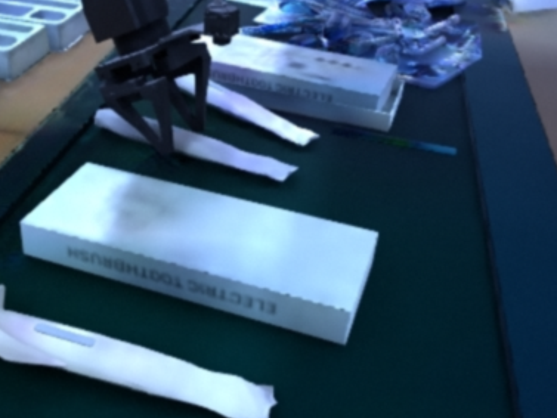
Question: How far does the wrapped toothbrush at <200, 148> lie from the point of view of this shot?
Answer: About 726 millimetres.

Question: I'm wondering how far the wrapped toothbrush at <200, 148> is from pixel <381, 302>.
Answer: About 253 millimetres.

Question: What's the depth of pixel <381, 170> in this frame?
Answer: About 761 millimetres.

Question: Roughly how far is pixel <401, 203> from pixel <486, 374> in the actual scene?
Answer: About 224 millimetres.

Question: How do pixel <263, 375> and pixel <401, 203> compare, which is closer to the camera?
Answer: Pixel <263, 375>.

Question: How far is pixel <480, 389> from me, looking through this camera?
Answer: About 510 millimetres.

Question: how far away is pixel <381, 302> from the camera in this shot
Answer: About 579 millimetres.

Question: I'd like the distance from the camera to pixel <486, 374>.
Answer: About 523 millimetres.

